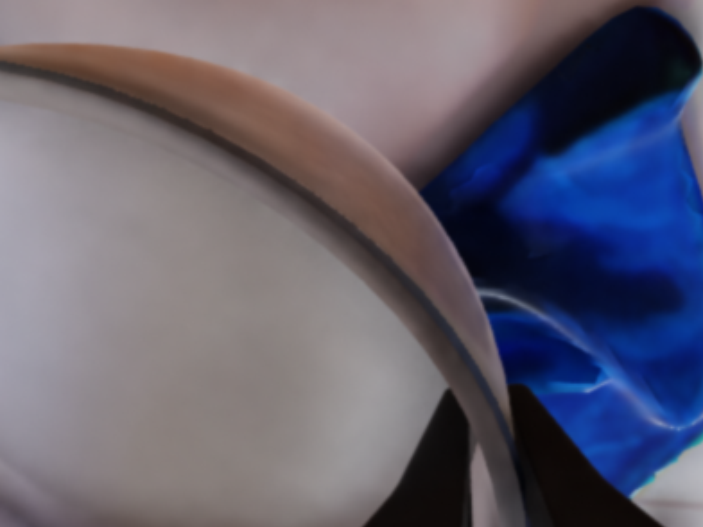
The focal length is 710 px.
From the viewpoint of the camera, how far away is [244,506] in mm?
147

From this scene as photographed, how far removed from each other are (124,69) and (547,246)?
139mm

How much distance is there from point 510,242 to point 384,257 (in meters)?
0.131

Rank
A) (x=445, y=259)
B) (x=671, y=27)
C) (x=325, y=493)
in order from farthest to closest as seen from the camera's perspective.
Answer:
(x=671, y=27) > (x=325, y=493) > (x=445, y=259)

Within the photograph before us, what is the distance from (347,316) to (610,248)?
0.117 m

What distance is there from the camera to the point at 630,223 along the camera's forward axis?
0.200m

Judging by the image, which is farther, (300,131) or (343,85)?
(343,85)

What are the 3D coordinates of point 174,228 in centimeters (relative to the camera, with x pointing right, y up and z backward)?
(-2.8, 0.6, -11.6)

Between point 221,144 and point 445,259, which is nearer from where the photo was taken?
point 221,144

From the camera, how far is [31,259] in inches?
4.99

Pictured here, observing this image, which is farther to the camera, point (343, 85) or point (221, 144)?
point (343, 85)

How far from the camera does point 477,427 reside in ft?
0.280

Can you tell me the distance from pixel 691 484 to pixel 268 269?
210 millimetres

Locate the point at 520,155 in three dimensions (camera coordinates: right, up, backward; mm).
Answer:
(46, 29, -186)

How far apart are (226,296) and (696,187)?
144 mm

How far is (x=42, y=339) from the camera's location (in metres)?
0.136

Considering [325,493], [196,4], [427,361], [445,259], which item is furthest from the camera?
[196,4]

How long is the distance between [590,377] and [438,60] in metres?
0.106

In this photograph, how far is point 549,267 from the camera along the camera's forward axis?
19.9 cm

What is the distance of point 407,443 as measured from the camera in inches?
5.06

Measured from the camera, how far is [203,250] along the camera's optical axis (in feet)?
0.385

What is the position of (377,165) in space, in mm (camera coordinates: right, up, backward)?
(4, 14, -99)

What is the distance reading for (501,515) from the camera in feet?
0.302
